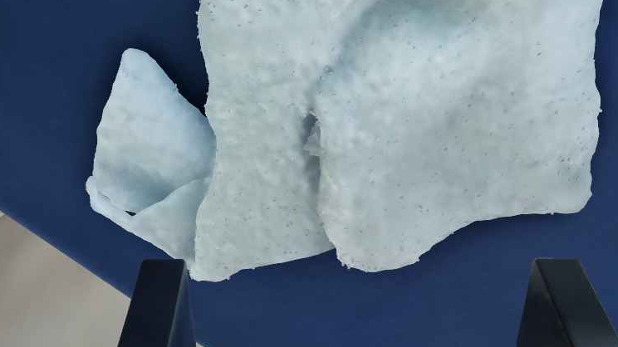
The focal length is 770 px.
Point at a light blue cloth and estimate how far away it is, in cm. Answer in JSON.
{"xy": [450, 93], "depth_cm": 19.4}
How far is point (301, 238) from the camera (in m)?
0.235
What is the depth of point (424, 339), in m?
0.308
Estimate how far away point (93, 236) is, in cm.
27.7
